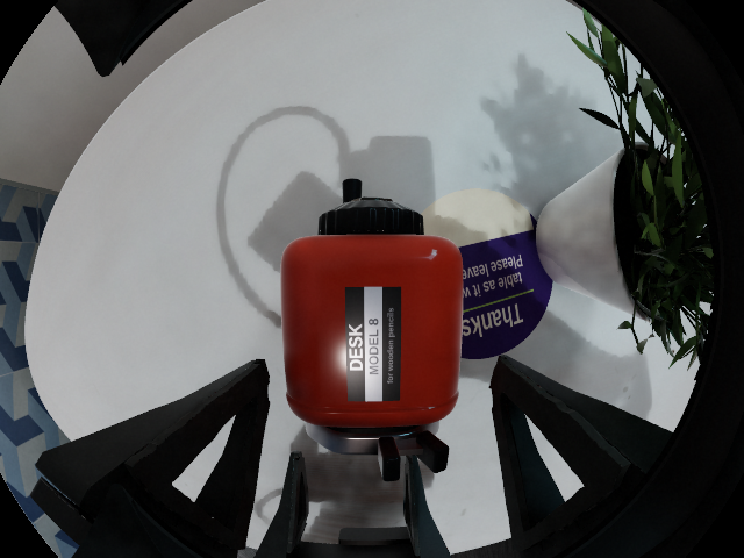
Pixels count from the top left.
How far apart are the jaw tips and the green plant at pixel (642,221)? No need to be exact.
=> approximately 6 inches
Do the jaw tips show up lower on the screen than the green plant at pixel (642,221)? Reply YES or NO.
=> YES
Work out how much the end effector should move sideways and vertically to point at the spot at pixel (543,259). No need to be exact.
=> right: 5 inches; up: 0 inches
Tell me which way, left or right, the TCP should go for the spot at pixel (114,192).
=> left
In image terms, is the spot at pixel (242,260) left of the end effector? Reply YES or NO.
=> YES
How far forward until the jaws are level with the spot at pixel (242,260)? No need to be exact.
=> approximately 4 inches
